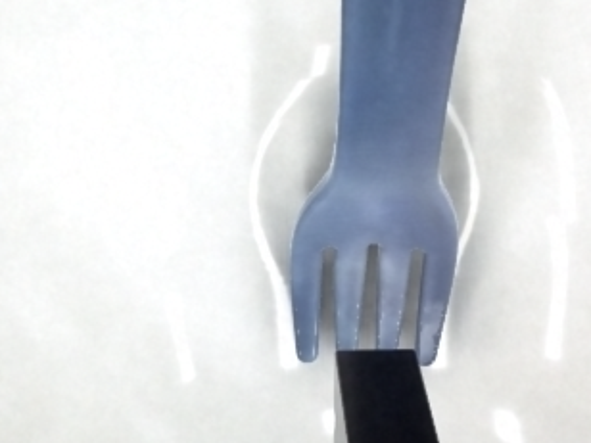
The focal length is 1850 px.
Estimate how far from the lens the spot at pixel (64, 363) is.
0.29 m.
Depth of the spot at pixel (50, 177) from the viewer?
0.27 m.
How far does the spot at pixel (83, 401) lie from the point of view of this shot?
0.29 m.
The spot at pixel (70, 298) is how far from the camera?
0.29 m.
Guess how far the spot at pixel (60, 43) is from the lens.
0.26 m.
